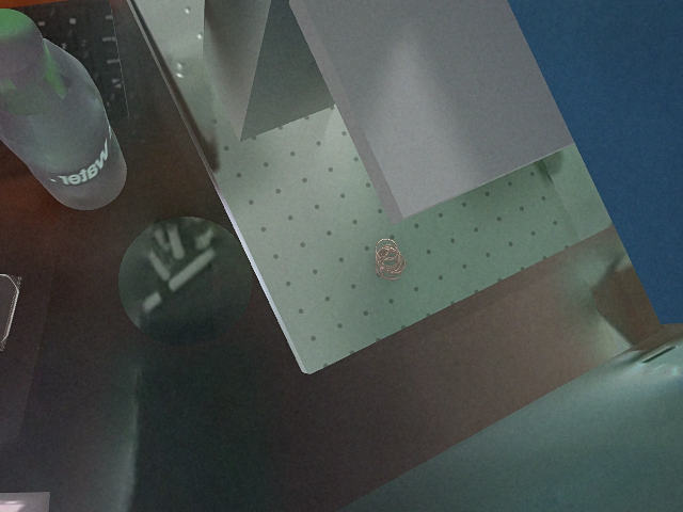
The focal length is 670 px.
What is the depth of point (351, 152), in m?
0.576
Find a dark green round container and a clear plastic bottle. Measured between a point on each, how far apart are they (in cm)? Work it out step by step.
Dark green round container: at (174, 306), depth ≈ 52.9 cm
Clear plastic bottle: at (84, 141), depth ≈ 39.5 cm
Gap in the image plane ≈ 10.9 cm
Depth gap = 52.9 − 39.5 = 13.4 cm
Distance = √(gap in the image plane² + depth gap²) = √(10.9² + 13.4²) = 17.3 cm
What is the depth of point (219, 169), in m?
0.549
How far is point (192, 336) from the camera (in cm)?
52.9
